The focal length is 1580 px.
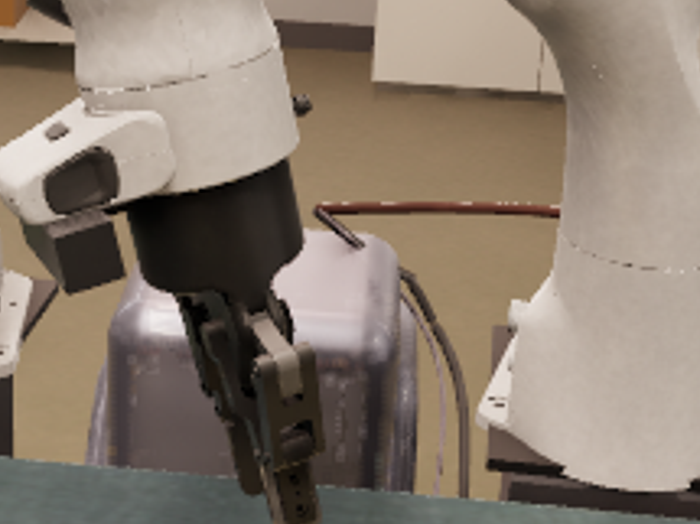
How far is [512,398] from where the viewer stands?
1.022m

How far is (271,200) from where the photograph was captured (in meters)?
0.672

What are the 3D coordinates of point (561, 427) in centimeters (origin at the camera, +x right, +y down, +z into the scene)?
(13.1, 10.3, 99.2)

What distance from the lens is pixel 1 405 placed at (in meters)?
1.135

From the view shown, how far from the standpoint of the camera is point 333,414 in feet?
3.683

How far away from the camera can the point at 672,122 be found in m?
0.902

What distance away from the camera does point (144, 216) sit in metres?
0.670

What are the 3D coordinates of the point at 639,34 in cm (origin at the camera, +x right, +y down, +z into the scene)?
(15.9, -12.5, 87.2)

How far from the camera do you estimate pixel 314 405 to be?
26.51 inches

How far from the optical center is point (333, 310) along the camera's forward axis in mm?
1127

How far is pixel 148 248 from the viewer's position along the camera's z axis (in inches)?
26.67

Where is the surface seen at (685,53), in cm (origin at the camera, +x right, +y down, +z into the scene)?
(18.6, -11.6, 88.4)
